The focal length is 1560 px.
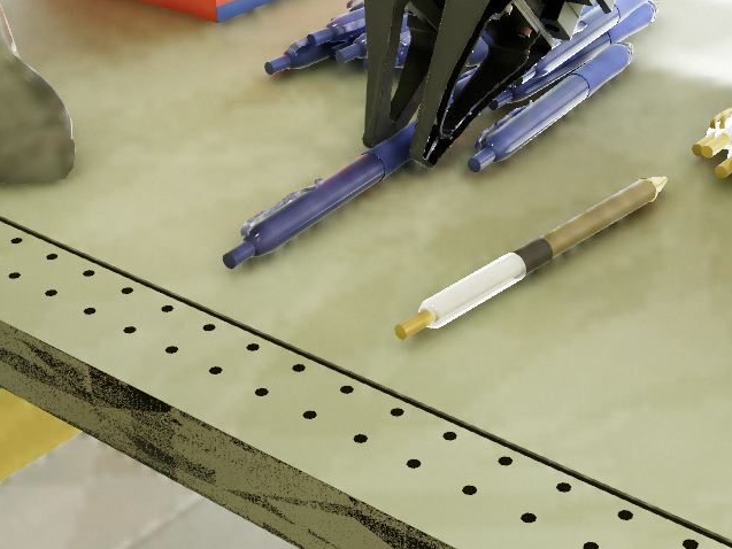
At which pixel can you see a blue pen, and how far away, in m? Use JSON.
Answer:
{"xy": [357, 23], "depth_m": 0.709}

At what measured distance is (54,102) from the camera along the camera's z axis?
24.28 inches

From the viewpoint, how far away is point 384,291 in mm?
532

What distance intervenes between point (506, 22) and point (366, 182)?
0.300ft

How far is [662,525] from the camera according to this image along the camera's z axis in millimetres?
419

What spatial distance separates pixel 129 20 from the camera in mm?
769

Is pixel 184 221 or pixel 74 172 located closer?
pixel 184 221

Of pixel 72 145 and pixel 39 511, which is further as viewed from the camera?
pixel 39 511

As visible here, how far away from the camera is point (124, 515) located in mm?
769

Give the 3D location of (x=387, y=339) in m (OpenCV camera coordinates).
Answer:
(0.007, 0.021, 0.505)

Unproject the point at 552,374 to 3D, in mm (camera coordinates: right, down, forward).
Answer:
(58, 31, 484)

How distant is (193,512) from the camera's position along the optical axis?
0.781 m

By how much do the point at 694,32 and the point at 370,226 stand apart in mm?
238

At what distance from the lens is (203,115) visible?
665 millimetres

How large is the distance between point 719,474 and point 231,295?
18.0 centimetres

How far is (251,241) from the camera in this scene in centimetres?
54.9

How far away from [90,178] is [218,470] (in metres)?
0.167

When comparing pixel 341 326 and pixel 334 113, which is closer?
pixel 341 326
